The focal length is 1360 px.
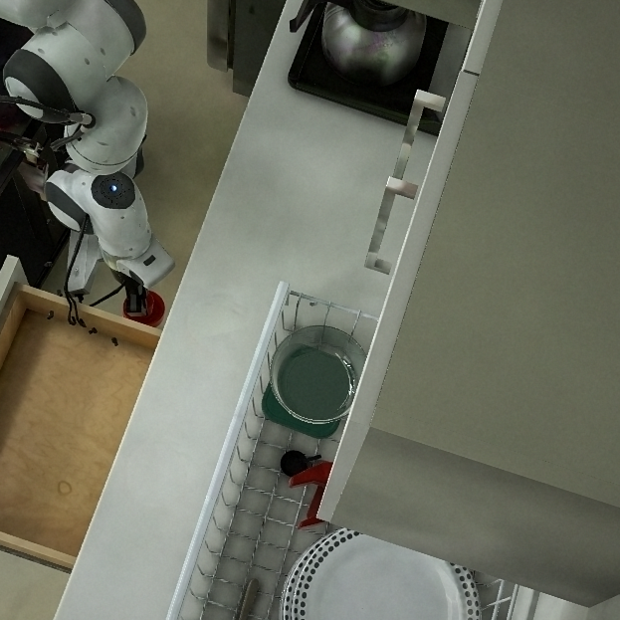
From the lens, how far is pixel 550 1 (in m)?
1.246

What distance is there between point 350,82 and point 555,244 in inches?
43.85

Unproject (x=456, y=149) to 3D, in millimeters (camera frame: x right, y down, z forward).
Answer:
(128, -141, 1192)

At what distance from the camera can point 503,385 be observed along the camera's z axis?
44.29 inches

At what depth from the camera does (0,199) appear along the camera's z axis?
2932 millimetres

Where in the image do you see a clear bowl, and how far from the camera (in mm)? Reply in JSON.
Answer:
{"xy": [334, 363], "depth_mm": 2069}

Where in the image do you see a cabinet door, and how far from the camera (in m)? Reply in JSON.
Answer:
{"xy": [442, 152], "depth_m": 1.193}

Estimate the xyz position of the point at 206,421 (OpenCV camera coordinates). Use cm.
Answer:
(-15.6, 16.8, 205.0)

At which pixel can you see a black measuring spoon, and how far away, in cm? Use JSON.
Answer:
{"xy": [291, 462], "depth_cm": 202.9}

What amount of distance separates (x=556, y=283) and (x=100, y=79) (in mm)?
884

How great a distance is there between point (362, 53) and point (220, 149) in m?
1.019

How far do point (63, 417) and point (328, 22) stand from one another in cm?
76.5

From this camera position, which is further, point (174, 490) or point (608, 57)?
point (174, 490)

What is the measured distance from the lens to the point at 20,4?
5.786 feet

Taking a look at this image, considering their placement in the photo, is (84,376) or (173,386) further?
(84,376)

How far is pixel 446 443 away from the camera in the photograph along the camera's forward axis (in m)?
1.106

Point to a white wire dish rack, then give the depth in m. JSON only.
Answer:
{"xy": [229, 455], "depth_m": 1.898}

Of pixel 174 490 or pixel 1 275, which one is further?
pixel 1 275

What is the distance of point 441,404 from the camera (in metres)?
1.117

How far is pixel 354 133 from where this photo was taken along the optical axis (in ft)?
7.279

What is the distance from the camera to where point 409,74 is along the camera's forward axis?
7.364 feet
